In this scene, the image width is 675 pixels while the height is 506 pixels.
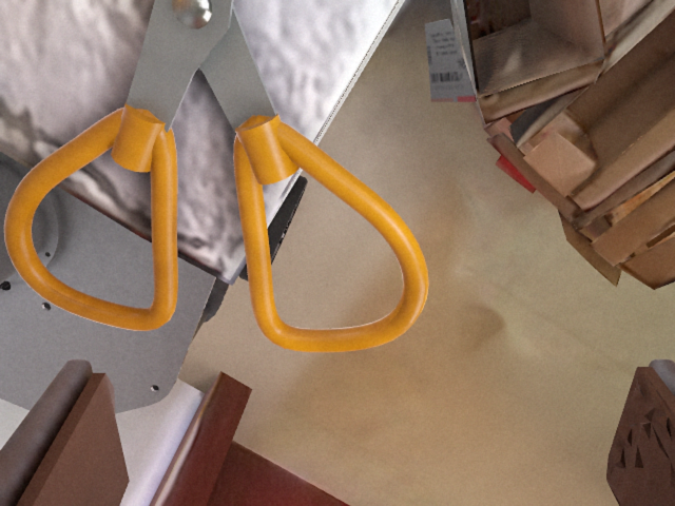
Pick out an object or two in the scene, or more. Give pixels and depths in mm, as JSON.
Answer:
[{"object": "yellow handled scissors", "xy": [234, 81], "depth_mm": 151}]

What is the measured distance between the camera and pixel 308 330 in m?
0.19

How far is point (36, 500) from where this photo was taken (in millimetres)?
73

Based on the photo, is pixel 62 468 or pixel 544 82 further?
pixel 544 82

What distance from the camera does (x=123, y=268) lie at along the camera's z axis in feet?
2.45

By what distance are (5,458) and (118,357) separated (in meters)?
0.79

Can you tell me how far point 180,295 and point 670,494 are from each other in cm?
71.3

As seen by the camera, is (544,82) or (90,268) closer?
(544,82)

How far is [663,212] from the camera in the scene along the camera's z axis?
0.61 m

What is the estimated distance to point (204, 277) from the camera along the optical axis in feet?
2.42

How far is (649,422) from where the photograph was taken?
0.303 feet

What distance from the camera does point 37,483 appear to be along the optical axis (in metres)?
0.07

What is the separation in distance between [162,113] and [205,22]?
0.089 feet

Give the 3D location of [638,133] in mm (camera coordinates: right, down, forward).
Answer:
(294, -117, 581)

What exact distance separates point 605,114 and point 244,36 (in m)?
0.61

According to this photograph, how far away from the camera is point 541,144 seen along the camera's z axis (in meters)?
0.60

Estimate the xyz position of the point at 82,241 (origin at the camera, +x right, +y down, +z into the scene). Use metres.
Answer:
(-0.316, -0.014, 0.738)

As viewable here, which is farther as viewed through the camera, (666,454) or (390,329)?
(390,329)
